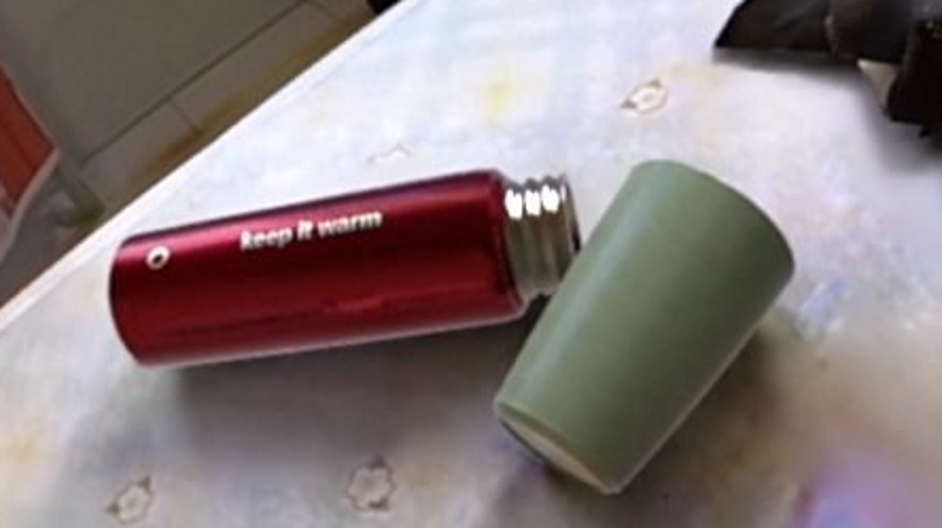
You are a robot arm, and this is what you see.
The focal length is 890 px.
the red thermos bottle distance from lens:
33.2 centimetres
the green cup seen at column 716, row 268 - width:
6.3 centimetres
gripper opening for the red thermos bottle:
5.9 centimetres
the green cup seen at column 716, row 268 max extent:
11.3 centimetres
